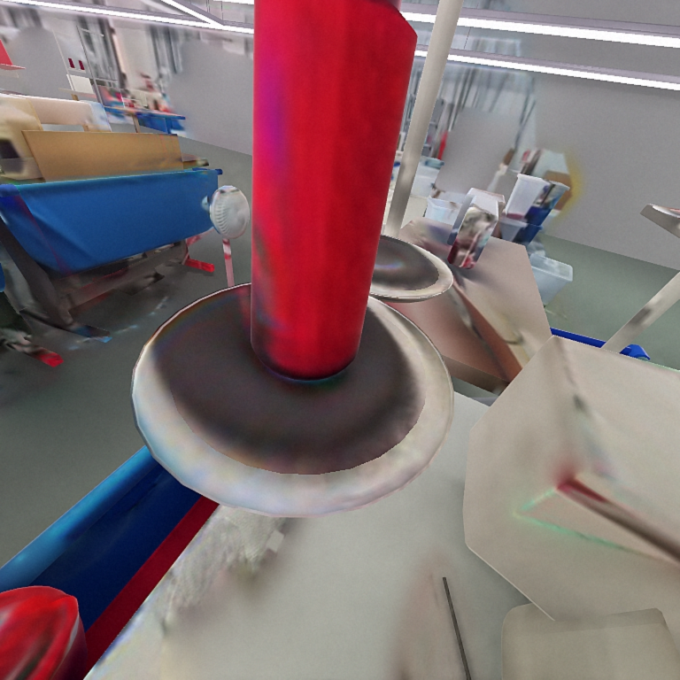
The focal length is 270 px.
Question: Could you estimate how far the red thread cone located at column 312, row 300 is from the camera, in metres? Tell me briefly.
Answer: Its depth is about 0.083m.

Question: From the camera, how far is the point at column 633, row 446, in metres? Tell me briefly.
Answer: About 0.146m from the camera.

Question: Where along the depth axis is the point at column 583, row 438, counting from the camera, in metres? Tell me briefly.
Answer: It's about 0.151m away.

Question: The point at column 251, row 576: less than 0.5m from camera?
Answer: Yes

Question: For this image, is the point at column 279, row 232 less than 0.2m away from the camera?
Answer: Yes

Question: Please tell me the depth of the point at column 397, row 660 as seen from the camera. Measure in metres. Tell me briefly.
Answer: About 0.210m.

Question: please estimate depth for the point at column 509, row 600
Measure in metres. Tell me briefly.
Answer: Approximately 0.249m.

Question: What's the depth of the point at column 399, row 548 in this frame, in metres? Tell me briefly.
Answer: 0.267m or so.

